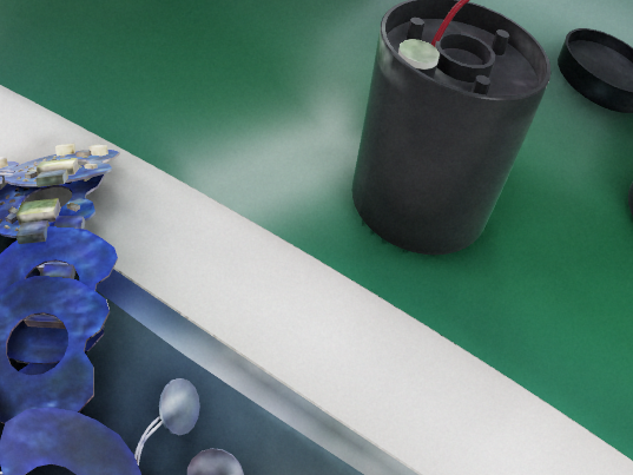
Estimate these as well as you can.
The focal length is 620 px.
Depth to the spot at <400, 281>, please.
Depth: 235 mm.
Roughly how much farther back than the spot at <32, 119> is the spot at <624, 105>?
I'd say 46 mm.
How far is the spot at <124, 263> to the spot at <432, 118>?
Looks like 122 mm.
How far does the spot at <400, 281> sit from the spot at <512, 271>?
That's roughly 49 mm.
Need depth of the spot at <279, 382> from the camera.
Approximately 200 mm.
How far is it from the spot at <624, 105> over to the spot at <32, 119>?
Just about 309 mm.
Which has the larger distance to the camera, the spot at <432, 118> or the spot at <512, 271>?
I'd go with the spot at <512, 271>.
